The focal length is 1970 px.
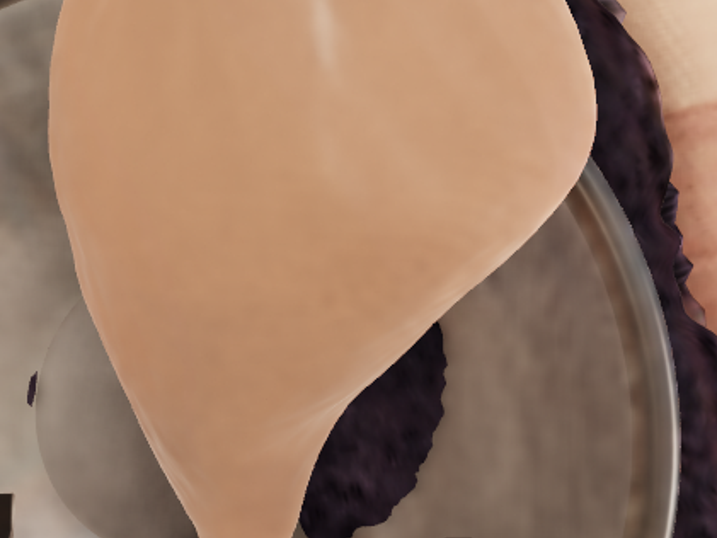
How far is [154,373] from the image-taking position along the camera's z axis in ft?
0.574

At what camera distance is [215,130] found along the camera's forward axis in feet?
0.507

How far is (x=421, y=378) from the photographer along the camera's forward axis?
0.702 ft

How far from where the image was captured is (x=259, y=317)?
0.161 meters

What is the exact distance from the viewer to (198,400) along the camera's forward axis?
0.173m

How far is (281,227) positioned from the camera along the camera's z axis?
15.5 centimetres

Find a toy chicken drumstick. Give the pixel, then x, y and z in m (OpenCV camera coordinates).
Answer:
[263,148], at (-0.007, -0.009, 0.152)

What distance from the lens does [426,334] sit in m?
0.214

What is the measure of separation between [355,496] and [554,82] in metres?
0.068

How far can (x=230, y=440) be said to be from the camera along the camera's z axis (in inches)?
6.98

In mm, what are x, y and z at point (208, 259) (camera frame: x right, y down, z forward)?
(-12, -1, 160)

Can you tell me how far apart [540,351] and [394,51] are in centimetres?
6.0

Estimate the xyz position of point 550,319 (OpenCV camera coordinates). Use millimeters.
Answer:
(19, 5, 201)
